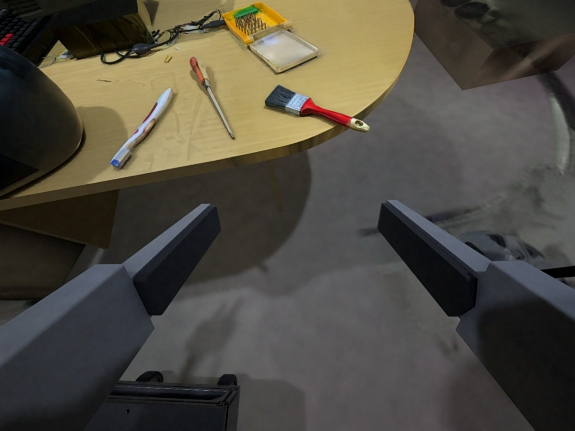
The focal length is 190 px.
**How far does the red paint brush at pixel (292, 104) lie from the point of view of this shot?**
approx. 33.3 cm

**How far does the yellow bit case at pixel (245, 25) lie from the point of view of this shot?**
approx. 46.0 cm

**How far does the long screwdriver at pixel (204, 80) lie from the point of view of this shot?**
approx. 36.9 cm

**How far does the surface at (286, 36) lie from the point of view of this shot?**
approx. 43.7 cm

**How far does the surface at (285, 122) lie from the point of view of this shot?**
approx. 33.3 cm

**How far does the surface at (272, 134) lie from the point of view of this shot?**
approx. 32.5 cm

